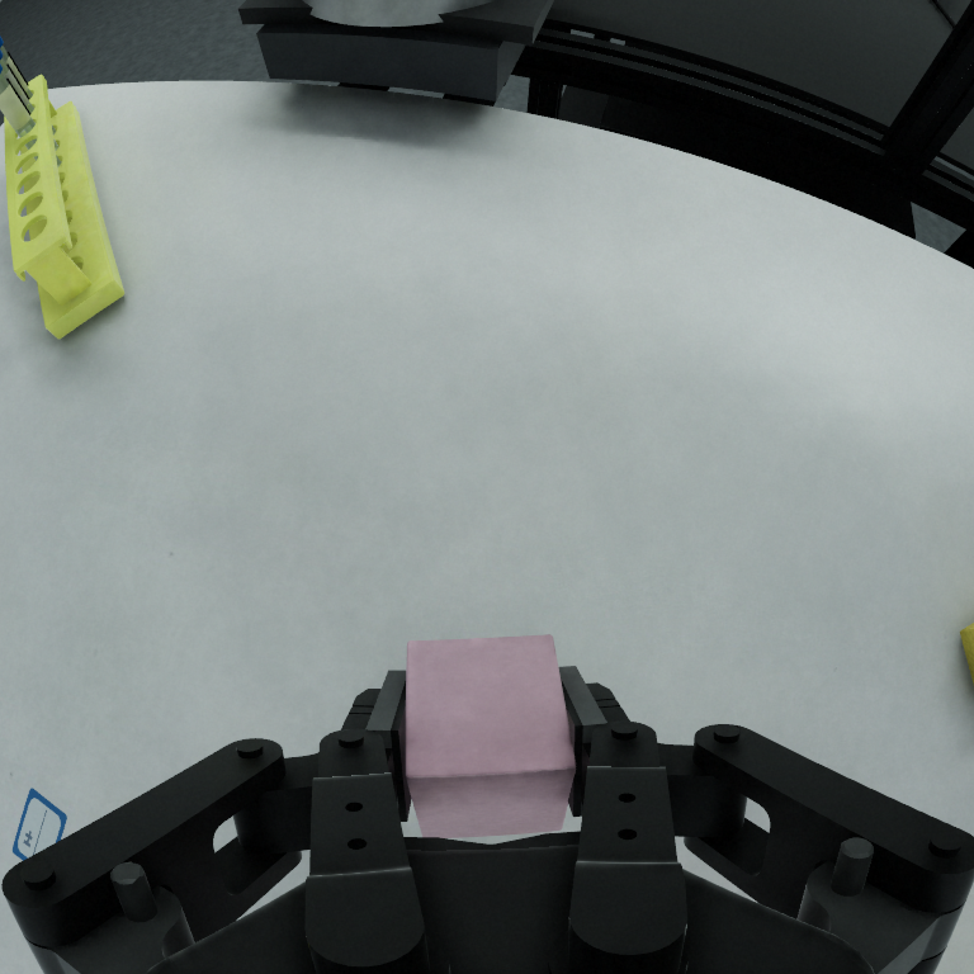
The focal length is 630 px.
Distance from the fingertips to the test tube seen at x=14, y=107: 38.9 cm.
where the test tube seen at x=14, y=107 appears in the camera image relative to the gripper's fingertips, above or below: Above.
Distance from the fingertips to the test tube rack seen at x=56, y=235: 27.7 cm.
